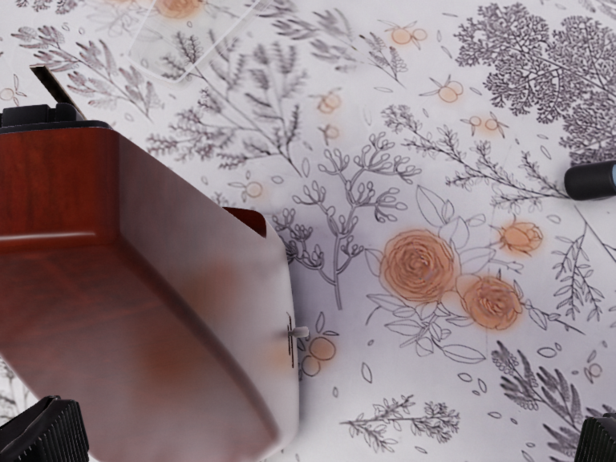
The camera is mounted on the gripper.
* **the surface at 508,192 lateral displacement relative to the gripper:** right by 94 mm
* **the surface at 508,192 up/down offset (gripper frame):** down by 59 mm
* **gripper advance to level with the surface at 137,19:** 315 mm
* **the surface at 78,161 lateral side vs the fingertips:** left
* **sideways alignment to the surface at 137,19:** left by 120 mm
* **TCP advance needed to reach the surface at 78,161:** 38 mm
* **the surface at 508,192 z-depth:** 328 mm
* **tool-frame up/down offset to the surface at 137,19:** up by 16 mm
